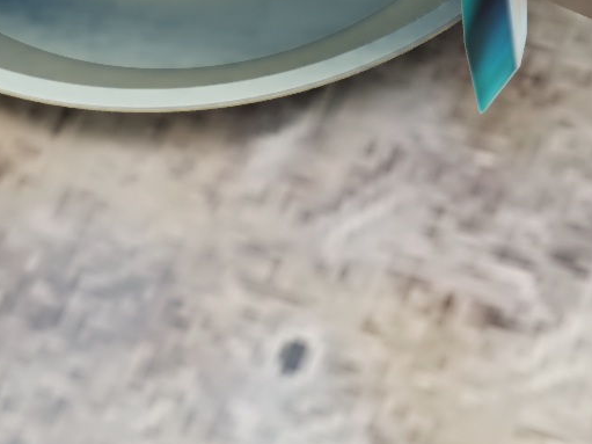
depth at point <240, 441>: 0.39 m.
depth reading for point <567, 348>: 0.40 m.
point <262, 193> depth (from camera): 0.42 m.
point <278, 117>–point <567, 348> distance: 0.06 m.
point <240, 441> → point <262, 193> length: 0.05 m.
